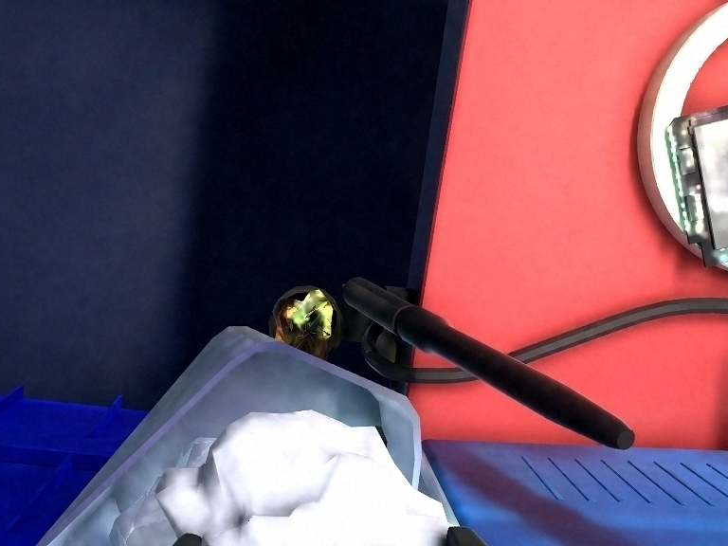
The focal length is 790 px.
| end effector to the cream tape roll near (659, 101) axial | 187 mm |
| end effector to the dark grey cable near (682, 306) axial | 169 mm |
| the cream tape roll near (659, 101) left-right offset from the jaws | Right 115 mm |
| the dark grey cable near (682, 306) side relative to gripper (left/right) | Right |
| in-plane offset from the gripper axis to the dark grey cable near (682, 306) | Right 129 mm; down 45 mm |
